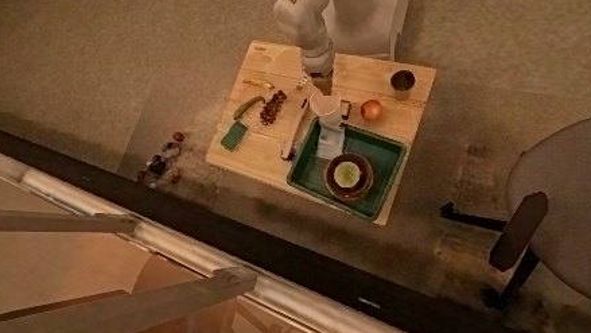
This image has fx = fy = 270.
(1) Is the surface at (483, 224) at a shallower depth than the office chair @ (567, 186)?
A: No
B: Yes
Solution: A
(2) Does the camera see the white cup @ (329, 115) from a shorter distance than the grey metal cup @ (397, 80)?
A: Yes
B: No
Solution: A
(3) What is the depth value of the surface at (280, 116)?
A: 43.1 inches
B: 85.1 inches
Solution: A
